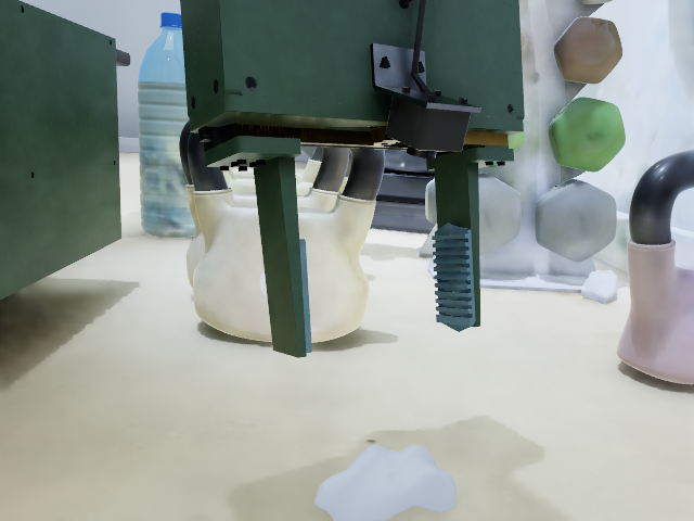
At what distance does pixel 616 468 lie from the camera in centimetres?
31.7

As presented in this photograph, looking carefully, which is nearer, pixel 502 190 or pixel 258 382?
pixel 258 382

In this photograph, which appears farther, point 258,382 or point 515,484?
point 258,382

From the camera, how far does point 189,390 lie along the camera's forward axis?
38.2 centimetres

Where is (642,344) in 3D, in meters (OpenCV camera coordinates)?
(0.213, 0.060, 0.428)

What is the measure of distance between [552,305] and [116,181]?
1.502ft

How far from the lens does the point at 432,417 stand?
0.36 metres

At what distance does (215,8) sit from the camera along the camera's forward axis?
0.21 m

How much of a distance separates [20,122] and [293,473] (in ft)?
0.96

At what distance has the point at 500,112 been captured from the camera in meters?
0.28

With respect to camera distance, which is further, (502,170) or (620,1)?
(620,1)

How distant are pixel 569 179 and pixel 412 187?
34.2 centimetres

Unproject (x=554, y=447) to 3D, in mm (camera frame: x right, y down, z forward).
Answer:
(117, 105, 335)

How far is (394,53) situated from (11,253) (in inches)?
11.53

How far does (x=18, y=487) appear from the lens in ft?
0.90

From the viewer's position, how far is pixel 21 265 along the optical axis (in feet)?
1.33

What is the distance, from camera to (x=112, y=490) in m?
0.28
